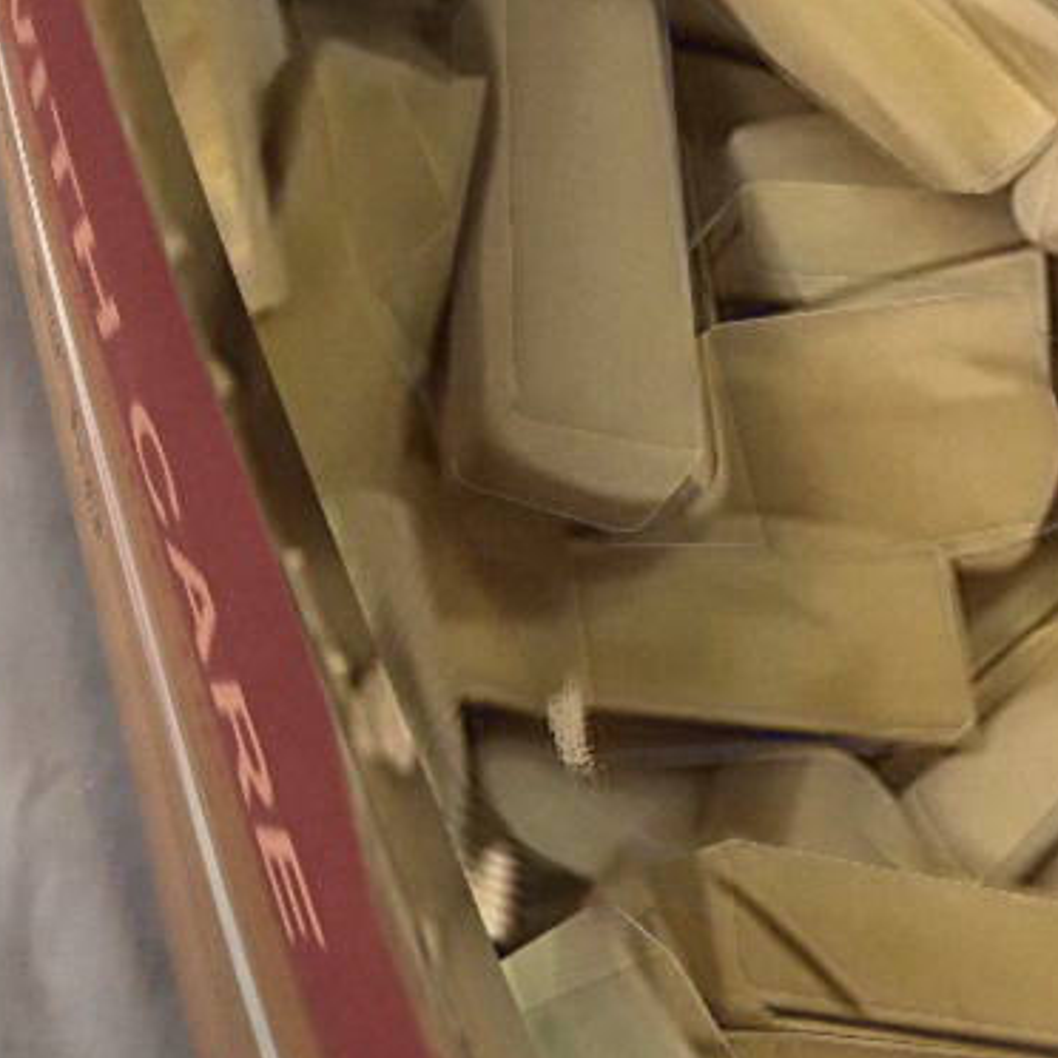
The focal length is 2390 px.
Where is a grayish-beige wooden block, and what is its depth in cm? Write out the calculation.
Pixel: (592, 246)
Edges: (452, 234), (685, 234)
Apparent span = 685 - 452 = 233 px
Real span ~ 3.6 cm
Depth = focal length * real span / apparent span = 2390 * 3.6 / 233 = 36.9 cm
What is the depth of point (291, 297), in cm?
38.5
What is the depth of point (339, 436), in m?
0.367
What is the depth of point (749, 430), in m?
0.388
